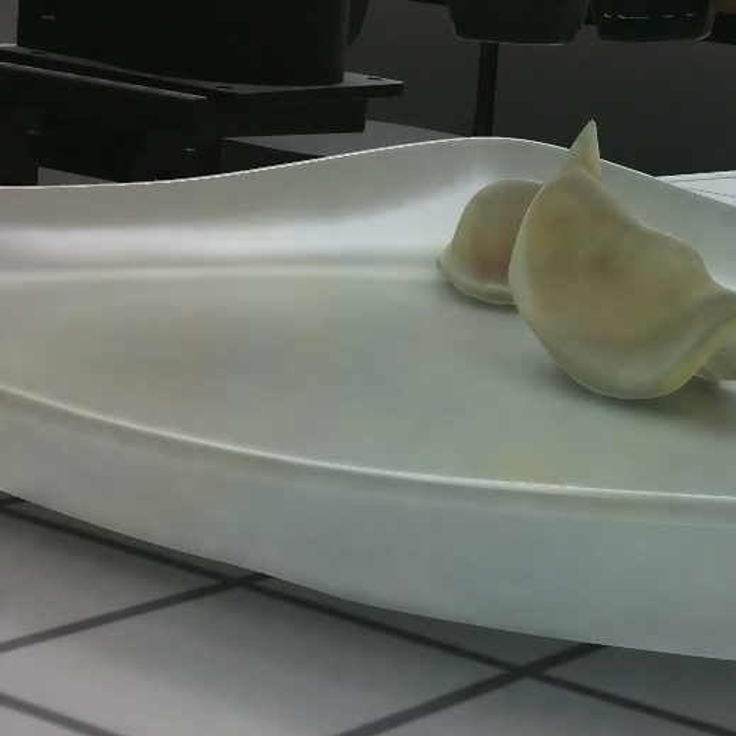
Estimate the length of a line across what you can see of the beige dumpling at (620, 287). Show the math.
Real span: about 4.1 cm
Opposite edges: (533, 199), (712, 381)
Apparent span = sqrt((712 - 533)^2 + (381 - 199)^2) = 255 px
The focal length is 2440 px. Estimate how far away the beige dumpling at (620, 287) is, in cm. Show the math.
Distance from the camera = focal length * real span / apparent span = 2440 * 4.1 / 255 = 39.2 cm
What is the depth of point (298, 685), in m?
0.24
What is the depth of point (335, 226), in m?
0.46
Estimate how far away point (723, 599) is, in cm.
23.3
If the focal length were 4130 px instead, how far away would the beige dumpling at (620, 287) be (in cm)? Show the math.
Distance from the camera = focal length * real span / apparent span = 4130 * 4.1 / 255 = 66.4 cm
